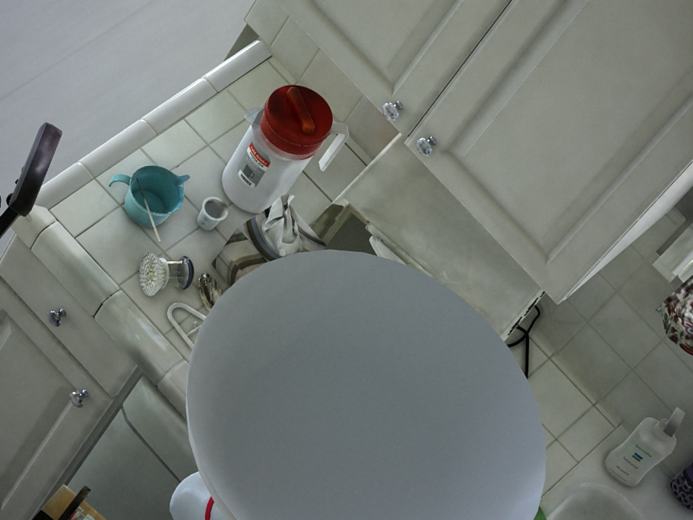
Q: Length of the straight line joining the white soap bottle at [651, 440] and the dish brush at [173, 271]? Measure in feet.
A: about 2.8 ft
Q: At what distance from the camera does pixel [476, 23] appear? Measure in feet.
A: about 13.0 ft
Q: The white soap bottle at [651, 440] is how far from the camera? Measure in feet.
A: about 14.9 ft
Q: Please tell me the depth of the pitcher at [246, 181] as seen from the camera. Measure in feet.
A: about 15.0 ft
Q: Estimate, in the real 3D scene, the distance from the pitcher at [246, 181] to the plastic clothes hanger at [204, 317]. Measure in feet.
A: about 0.8 ft
